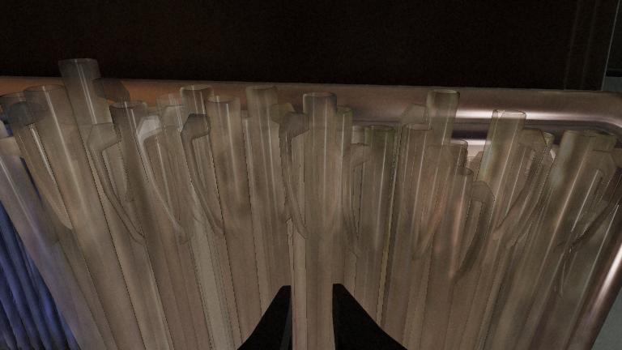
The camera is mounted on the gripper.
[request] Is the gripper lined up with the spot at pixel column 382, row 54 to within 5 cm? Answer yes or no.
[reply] No.
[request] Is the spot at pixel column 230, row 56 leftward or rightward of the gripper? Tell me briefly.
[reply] Left, no doubt.
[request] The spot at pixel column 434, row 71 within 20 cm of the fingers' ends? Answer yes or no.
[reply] Yes.
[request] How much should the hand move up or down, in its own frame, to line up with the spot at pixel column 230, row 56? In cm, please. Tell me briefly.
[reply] It's 7.5 cm up.
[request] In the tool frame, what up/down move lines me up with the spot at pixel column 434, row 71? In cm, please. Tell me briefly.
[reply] Move the gripper 7.0 cm up.
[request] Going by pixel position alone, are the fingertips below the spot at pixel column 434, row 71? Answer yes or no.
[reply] Yes.
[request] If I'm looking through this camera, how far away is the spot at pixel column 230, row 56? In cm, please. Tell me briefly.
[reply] The depth is 12.1 cm.
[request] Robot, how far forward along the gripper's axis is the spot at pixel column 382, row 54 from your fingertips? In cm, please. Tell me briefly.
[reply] Estimated 4.2 cm.
